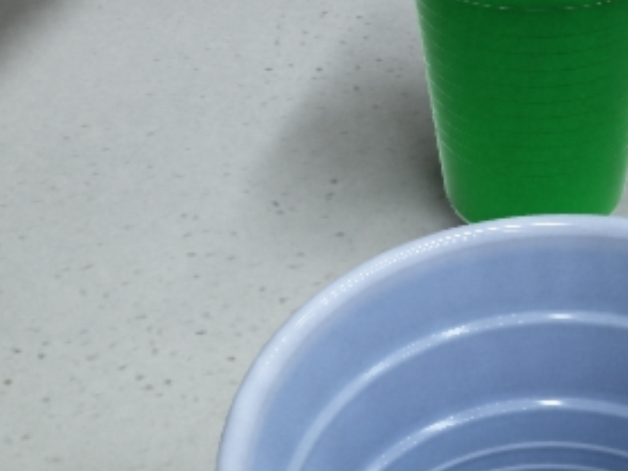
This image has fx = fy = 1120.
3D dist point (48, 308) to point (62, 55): 153 millimetres
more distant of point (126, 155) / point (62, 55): point (62, 55)
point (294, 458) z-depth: 153 millimetres
